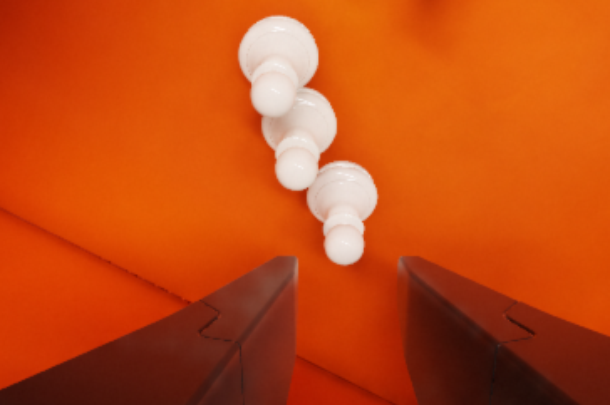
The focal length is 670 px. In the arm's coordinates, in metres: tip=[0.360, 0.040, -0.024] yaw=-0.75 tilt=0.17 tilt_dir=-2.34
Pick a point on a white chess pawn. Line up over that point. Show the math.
White chess pawn: pixel (346, 181)
Going straight down, the gripper lands at: (346, 259)
Error right in the picture: about 0.000 m
Error up in the picture: about 0.007 m
Picture right, in the arm's axes = (cos(yaw), sin(yaw)) = (cos(-0.75), sin(-0.75)) = (0.732, -0.682)
Picture up, in the arm's axes = (-sin(yaw), cos(yaw)) = (0.682, 0.732)
Move = error right * picture right + error up * picture up = 0.000 * (0.732, -0.682) + 0.007 * (0.682, 0.732) = (0.005, 0.005) m
New position = tip + move = (0.360, 0.040) + (0.005, 0.005) = (0.365, 0.045) m
Length of the move = sqrt(0.005^2 + 0.005^2) = 0.007 m
Lined up before moving (within 0.02 m)? 0.007 < 0.02, so yes
